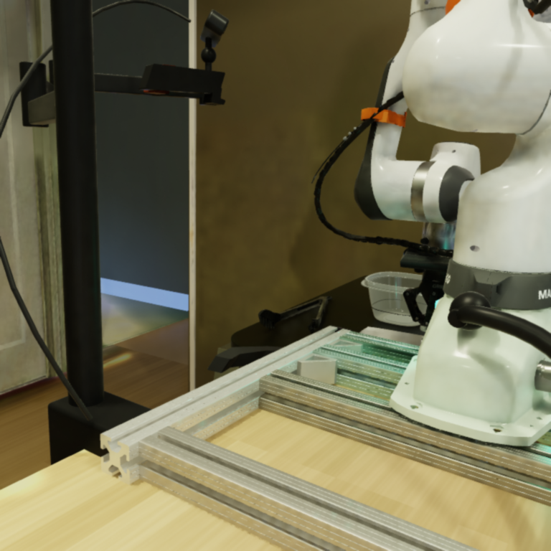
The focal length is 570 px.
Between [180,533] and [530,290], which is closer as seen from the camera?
[180,533]

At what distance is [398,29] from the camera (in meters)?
1.584

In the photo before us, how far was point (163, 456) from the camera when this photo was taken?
19.23 inches

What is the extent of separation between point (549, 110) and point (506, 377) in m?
0.261

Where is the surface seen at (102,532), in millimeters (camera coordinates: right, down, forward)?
(-134, 199, 440)

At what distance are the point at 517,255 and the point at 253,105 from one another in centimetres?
142.9

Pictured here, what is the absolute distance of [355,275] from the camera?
1772mm

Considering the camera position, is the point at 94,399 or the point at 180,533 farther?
the point at 94,399

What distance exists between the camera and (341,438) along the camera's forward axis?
0.601 meters

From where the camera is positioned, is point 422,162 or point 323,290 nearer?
point 422,162

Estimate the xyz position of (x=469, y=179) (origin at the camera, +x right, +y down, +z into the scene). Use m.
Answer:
(0.297, -0.146, 0.869)

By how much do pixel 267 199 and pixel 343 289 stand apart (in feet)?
1.721

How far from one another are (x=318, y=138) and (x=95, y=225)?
4.269 feet

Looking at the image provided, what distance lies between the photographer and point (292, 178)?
183.0cm

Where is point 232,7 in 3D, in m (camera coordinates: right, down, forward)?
(-0.138, -0.867, 1.839)

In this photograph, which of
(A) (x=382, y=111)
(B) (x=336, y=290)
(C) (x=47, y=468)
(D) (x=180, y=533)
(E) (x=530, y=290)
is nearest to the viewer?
(D) (x=180, y=533)

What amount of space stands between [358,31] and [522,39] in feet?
3.959

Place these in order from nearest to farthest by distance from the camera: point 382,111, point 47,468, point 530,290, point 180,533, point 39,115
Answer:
point 180,533 < point 47,468 < point 530,290 < point 39,115 < point 382,111

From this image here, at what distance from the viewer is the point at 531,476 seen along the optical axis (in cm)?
51.0

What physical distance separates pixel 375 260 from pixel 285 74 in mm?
646

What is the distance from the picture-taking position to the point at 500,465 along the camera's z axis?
0.512 m

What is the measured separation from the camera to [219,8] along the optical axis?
186.6 cm

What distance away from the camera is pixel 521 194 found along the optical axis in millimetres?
562
